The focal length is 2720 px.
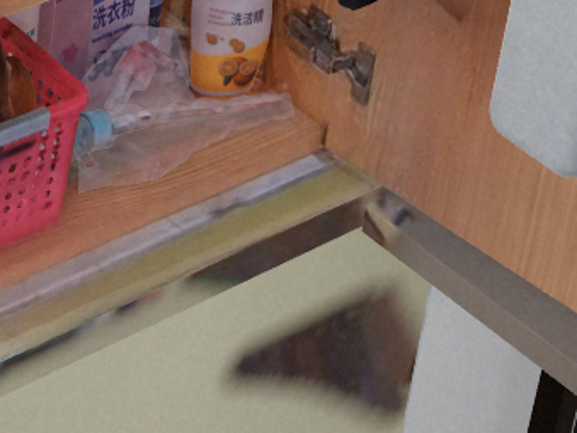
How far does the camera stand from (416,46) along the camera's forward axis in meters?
2.392

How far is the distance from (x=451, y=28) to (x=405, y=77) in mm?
83

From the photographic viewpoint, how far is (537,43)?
1.837m

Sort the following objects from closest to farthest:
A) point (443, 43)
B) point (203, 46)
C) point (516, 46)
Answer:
point (516, 46) → point (443, 43) → point (203, 46)

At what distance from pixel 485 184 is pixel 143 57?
1.117 feet

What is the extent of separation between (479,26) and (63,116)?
0.363 metres

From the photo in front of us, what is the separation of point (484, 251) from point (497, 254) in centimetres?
1.6

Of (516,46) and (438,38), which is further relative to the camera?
(438,38)

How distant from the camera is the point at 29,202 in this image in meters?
2.330

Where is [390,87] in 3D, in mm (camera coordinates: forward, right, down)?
(2435, 91, -115)

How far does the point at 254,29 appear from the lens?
2514mm

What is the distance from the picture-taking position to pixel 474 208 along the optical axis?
7.930 ft

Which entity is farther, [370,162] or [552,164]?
[370,162]

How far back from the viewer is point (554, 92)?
6.038 feet

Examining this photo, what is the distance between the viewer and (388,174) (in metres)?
2.479

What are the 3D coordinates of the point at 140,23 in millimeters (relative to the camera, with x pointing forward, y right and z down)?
(2526, -137, -179)

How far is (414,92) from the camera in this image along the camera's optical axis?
241.5cm

